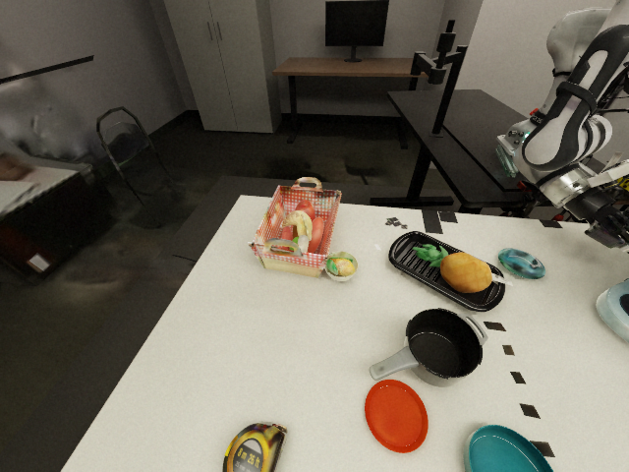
1. Tell me the distance from the camera to the red saucer at (402, 408).
0.425 m
2. Say whether the toy corn at (341, 264) is located less than 0.9 m from the camera that shot this.
Yes
3. how far the toy corn at (341, 264) from the toy banana at (303, 234)
0.112 m
4. From this vantage point, how far off is the orange plush pineapple at (466, 272)?
0.540 m
5. Which has more distance from the camera: the toy banana at (303, 234) or the black pot at (442, 352)?
The toy banana
